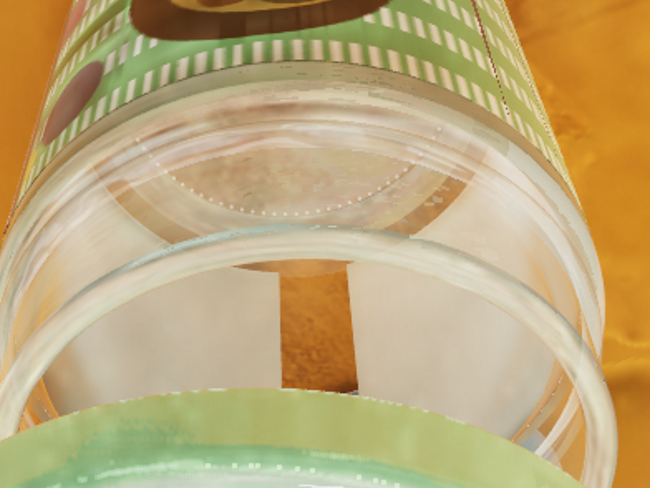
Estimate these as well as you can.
Out of point (x=309, y=57) and point (x=173, y=316), which is closer in? Point (x=309, y=57).
Find out if point (x=617, y=327) is farther than 0.2 m from the camera
Answer yes or no. Yes.
If you measured from the camera, would point (x=9, y=455) or point (x=476, y=410) be closer? Point (x=9, y=455).
Point (x=448, y=387) is how far from the camera? 0.204 m.
Range to point (x=88, y=95)? 0.156 m.
